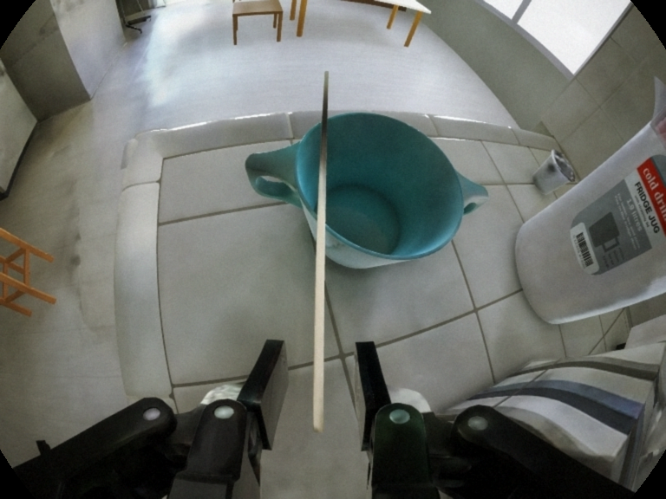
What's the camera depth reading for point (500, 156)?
around 0.266 meters
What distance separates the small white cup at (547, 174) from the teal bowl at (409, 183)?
around 0.216 meters
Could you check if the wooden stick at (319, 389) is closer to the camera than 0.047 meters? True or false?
false
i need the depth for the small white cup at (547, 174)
around 0.238 meters
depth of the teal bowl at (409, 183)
around 0.177 meters
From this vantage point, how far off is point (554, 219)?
around 0.167 meters
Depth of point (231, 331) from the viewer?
around 0.150 meters
